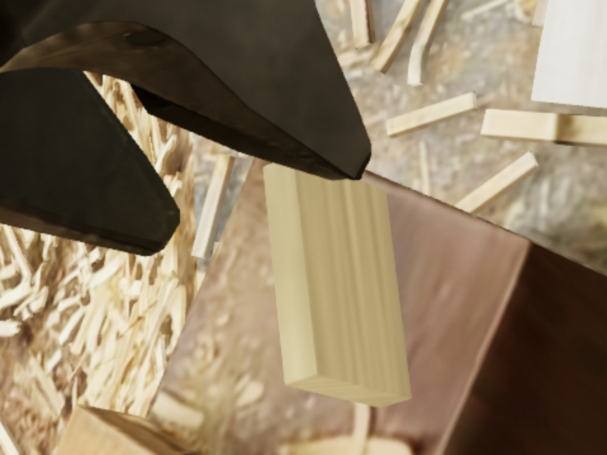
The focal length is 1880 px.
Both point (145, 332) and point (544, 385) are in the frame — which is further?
point (145, 332)

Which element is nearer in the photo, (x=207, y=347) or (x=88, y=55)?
(x=88, y=55)

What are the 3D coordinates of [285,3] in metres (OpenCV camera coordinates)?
(-0.003, -0.038, 0.320)

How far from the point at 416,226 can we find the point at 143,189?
55 millimetres

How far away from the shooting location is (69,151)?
34.6 cm

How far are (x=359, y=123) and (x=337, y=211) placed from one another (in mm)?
27

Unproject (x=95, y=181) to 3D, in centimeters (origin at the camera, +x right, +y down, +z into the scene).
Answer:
(-3.9, -0.8, 34.9)

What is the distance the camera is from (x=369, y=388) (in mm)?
356

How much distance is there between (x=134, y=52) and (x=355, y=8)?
26.6 centimetres

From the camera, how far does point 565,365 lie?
14.84 inches

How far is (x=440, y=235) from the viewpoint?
1.216ft

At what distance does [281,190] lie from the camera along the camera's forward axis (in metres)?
0.358

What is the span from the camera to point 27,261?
72.8 centimetres

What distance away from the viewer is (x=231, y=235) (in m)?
0.405

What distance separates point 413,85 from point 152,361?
0.455 ft

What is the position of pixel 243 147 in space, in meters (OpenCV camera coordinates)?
(-0.010, -0.013, 0.317)

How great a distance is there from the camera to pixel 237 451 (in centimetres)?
39.0

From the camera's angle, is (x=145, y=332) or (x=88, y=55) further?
(x=145, y=332)

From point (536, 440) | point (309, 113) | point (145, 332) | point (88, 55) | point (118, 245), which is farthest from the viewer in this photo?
point (145, 332)

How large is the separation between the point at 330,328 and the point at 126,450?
0.187 feet

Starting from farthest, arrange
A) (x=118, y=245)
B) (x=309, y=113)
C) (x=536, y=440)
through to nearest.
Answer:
(x=536, y=440) > (x=118, y=245) > (x=309, y=113)

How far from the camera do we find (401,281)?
374 mm

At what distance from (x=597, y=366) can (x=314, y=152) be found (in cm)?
9.4
